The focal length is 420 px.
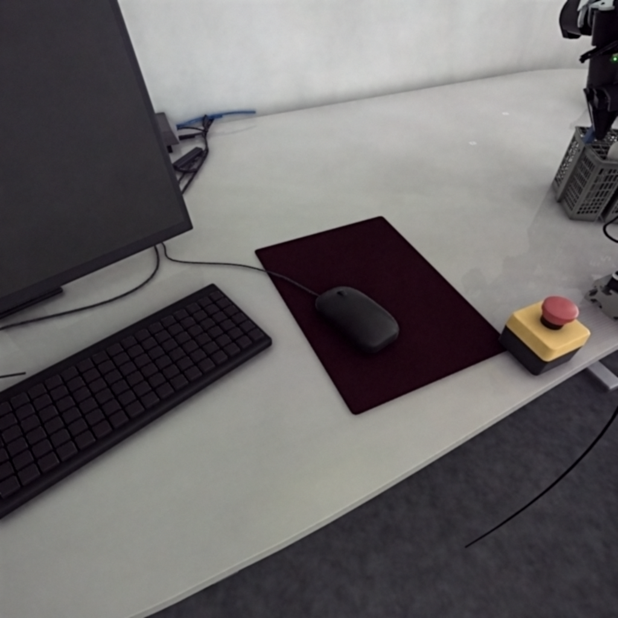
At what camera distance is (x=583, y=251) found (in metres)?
0.73

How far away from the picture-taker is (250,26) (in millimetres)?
964

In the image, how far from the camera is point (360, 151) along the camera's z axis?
3.225ft

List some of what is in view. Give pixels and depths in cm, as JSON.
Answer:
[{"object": "keyboard", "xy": [156, 363], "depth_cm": 53.2}, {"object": "black cable adapter", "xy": [180, 162], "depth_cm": 89.7}, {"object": "stop button", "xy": [541, 323], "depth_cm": 53.1}, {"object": "mouse", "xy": [345, 314], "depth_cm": 56.7}]

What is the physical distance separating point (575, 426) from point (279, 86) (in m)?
1.34

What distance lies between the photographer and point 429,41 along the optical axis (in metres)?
1.18

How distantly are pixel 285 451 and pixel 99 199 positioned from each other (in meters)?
0.42

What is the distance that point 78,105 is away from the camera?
0.52m

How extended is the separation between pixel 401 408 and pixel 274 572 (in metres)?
0.76

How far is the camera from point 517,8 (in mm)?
1232

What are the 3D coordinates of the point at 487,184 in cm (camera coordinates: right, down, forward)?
(37.9, -26.2, 88.4)

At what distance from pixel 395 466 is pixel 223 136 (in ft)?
2.89

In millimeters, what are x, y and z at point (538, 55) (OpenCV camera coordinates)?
(758, -838, 1382)

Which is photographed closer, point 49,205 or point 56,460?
point 56,460

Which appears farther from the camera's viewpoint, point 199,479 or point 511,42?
point 511,42

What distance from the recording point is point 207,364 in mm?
526

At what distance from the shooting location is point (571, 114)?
1.15 meters

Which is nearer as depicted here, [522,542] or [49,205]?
[49,205]
